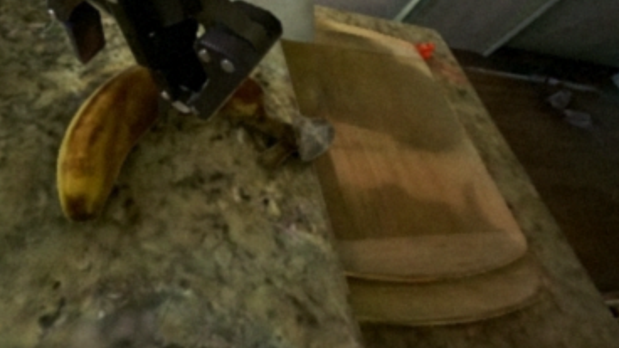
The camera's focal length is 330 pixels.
Query: Is pixel <78, 268> further away from the camera than pixel <429, 130>?
Result: No
Query: Report the depth value at pixel <349, 172>. A rough figure will do. Don't use digits.
Result: Sixteen inches
Query: Is it pixel <470, 110> or pixel <453, 190> that's farther from the camera?
Result: Pixel <470, 110>
Query: How much distance lies between pixel <429, 130> and pixel <453, 190>, point to point? A rough figure will do. Don't use digits.
Result: Four inches
